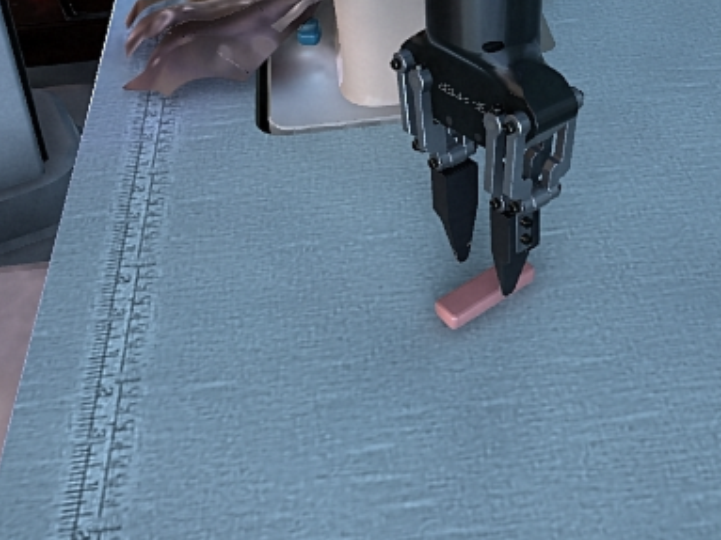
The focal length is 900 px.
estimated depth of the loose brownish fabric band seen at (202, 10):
66.3 centimeters
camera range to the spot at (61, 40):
147.4 centimeters
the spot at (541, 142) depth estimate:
39.5 centimeters
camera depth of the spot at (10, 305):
84.9 centimeters
